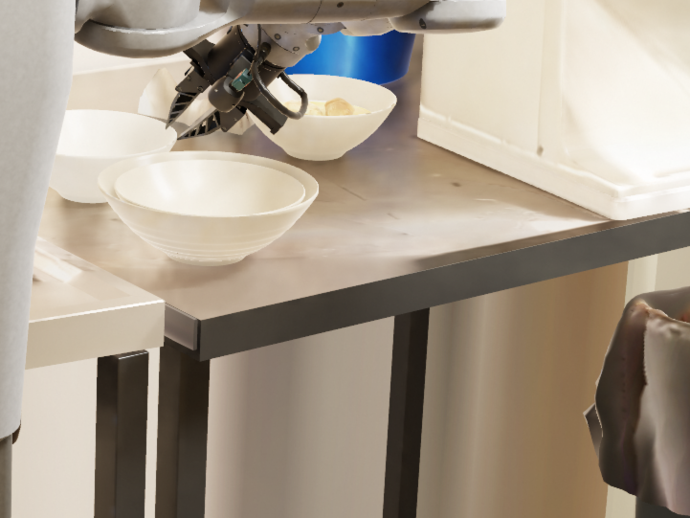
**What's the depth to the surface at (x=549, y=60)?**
About 2.70 metres

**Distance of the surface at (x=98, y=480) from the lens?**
About 2.37 metres

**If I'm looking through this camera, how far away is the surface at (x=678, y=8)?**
About 2.76 metres

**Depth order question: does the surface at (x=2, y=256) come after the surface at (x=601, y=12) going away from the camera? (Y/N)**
N

